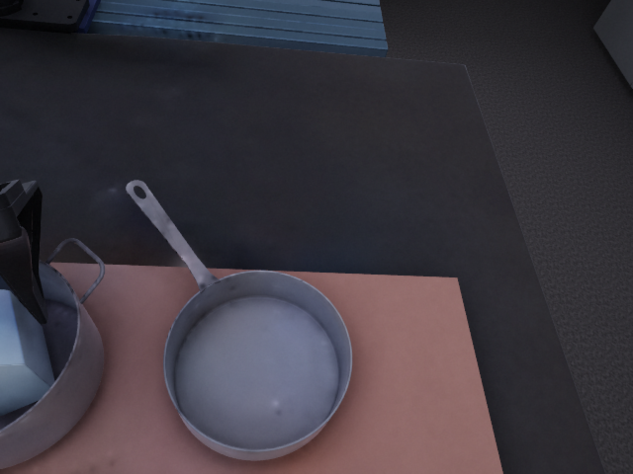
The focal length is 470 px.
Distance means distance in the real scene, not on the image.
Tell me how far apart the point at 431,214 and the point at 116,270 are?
11.92 inches

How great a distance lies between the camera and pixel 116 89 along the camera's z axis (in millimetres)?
530

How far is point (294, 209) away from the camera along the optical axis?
46.2 cm

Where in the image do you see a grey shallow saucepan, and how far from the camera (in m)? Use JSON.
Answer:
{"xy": [254, 361], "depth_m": 0.322}

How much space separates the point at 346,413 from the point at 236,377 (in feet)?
0.26

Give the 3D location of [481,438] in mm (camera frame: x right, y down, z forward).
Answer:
(112, 138, 317)

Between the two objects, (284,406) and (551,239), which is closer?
(284,406)

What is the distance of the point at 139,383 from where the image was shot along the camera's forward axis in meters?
0.31

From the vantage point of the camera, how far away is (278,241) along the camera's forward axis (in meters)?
0.44

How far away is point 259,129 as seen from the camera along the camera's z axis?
1.708 feet

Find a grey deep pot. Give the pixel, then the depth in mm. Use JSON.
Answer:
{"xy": [67, 356], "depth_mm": 309}

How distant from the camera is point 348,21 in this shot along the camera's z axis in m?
0.68

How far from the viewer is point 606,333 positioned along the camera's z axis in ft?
4.53

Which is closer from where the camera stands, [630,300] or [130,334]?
[130,334]

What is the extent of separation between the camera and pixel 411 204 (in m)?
0.48

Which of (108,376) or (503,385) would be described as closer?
(108,376)

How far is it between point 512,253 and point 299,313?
0.24 meters

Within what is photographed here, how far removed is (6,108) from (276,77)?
0.30 m

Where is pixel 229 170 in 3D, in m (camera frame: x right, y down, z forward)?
(-0.089, -0.069, 0.482)
